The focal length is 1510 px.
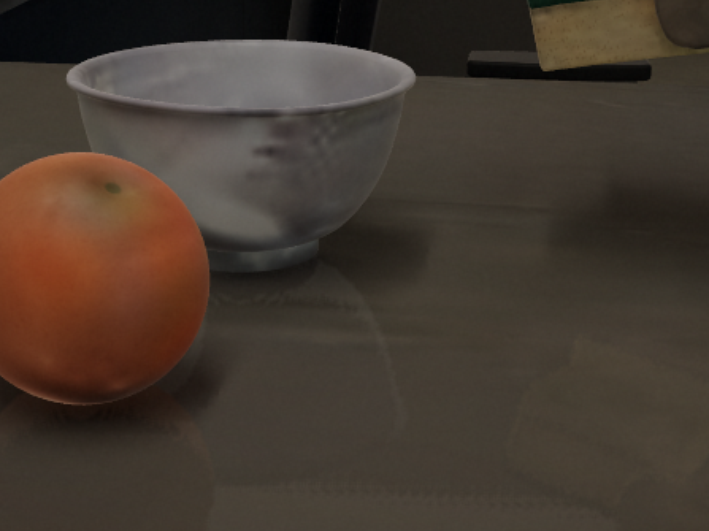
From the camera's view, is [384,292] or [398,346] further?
[384,292]

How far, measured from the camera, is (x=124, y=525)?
37.8cm

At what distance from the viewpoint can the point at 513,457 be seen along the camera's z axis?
41.8 cm

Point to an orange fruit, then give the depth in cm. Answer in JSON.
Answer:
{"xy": [37, 286], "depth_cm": 41.1}

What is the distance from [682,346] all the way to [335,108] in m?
0.140

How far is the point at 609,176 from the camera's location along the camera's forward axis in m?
0.692

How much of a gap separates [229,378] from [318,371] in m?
0.028

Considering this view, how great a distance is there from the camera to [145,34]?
6.810 feet

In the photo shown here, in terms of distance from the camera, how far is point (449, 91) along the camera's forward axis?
33.85 inches

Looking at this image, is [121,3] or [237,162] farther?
[121,3]

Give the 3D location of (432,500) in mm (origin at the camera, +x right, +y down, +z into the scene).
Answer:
(20, 61, 393)

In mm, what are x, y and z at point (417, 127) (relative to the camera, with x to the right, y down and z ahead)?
(33, -71, 777)

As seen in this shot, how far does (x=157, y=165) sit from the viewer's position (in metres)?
0.522

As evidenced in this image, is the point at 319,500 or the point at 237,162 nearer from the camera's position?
the point at 319,500

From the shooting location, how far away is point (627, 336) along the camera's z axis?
0.505 m

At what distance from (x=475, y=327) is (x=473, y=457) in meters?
0.099

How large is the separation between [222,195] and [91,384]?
0.380 feet

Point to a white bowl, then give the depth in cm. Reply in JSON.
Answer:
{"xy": [262, 173], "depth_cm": 51.7}

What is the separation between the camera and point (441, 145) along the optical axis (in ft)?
2.439
